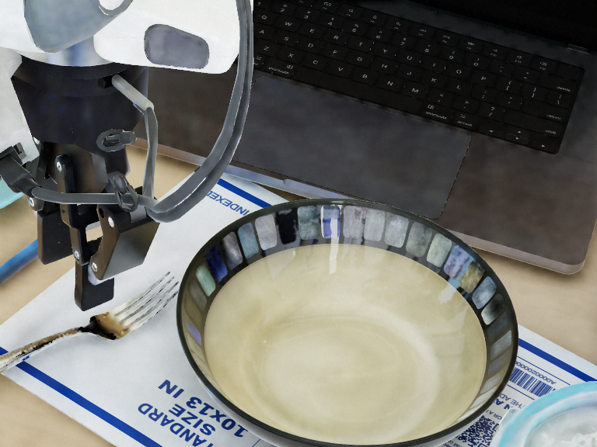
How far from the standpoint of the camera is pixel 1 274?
1.02m

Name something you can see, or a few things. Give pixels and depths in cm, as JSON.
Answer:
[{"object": "bowl", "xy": [322, 337], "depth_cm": 100.7}, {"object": "silver fork", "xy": [101, 327], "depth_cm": 99.9}]

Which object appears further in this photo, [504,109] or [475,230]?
[504,109]

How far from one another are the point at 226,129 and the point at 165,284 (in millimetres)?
363

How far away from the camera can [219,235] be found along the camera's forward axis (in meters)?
0.99

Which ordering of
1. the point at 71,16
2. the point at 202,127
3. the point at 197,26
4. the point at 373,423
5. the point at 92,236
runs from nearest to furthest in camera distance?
the point at 71,16 → the point at 197,26 → the point at 373,423 → the point at 92,236 → the point at 202,127

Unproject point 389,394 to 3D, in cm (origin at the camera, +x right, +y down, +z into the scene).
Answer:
(5.4, 10.1, 97.5)

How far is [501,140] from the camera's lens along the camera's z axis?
3.818 feet

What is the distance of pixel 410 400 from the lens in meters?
0.97

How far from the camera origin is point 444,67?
122.1 centimetres

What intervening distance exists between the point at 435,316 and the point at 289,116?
0.717 feet

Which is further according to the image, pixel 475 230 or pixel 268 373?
pixel 475 230

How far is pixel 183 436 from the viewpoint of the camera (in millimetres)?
946

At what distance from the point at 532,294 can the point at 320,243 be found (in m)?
0.15

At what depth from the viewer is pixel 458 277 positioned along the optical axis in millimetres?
1002

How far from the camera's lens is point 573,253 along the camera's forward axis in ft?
3.55

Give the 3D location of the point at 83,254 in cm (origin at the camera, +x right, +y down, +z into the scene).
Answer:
(-11.6, 1.7, 89.4)

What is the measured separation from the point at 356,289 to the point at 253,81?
0.732 ft
